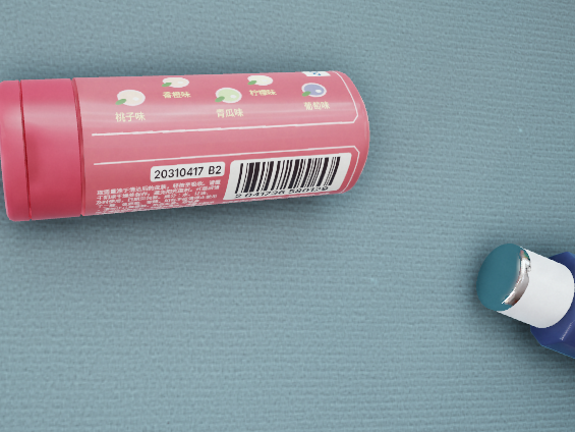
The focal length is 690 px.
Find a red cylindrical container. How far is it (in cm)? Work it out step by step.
Location: (280, 136)
Edge pixels: (81, 146), (369, 124)
Span in pixels = √((369 − 81)² + (146 − 124)²) = 289 px
Real span ≈ 7.2 cm
Distance = focal length × real span / span in pixels = 690 × 7.2 / 289 = 17.2 cm
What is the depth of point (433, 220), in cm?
21.3
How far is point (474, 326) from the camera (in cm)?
21.2
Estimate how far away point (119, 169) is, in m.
0.158
